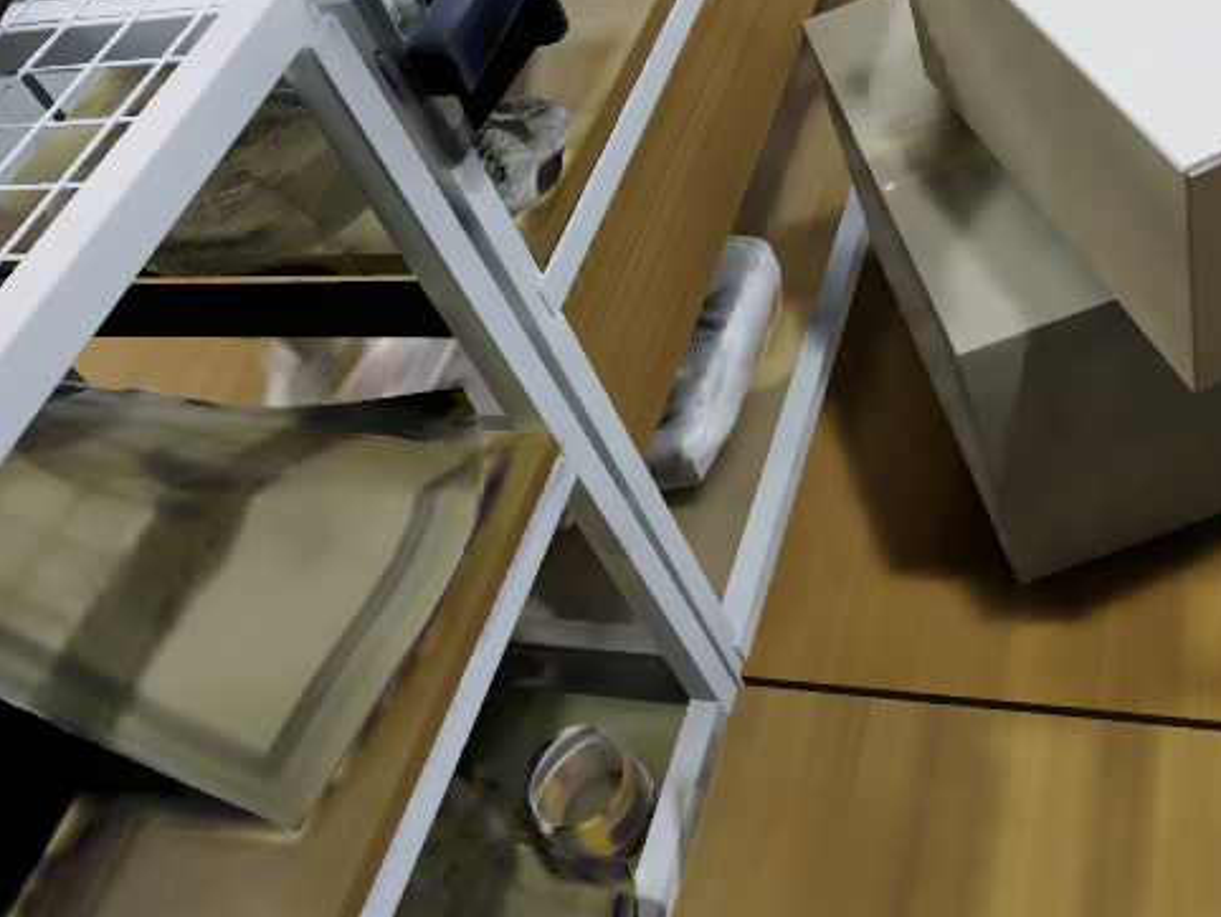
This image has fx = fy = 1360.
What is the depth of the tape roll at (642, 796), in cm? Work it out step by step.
Actual span ≈ 8.2 cm
Edge pixels: (547, 840), (633, 755)
Apparent span = √((633 − 547)² + (840 − 755)²) = 121 px
Distance = focal length × actual span / apparent span = 1360 × 8.2 / 121 = 92.2 cm
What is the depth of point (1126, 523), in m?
1.028
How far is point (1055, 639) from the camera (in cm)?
102.0
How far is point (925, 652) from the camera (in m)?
1.040
